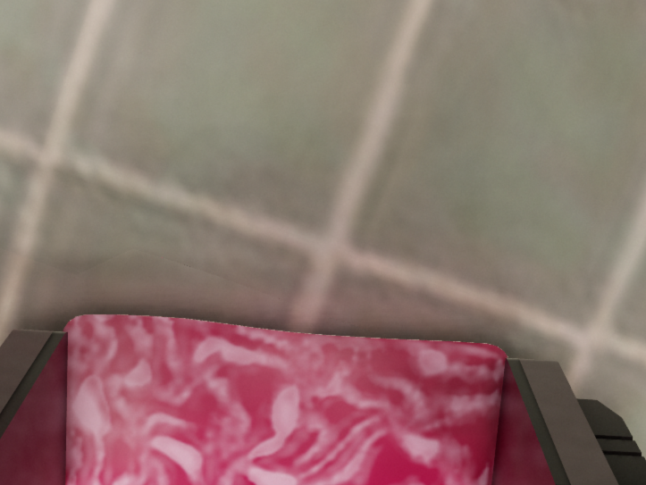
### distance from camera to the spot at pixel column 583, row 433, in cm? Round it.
about 13 cm

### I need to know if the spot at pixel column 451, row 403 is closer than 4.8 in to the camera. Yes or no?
no

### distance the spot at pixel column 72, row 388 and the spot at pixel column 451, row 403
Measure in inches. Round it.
about 2 in

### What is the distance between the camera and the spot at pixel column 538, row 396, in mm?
about 140 mm

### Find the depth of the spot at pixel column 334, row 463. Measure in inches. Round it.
about 6 in

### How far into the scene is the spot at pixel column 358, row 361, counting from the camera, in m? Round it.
about 0.15 m

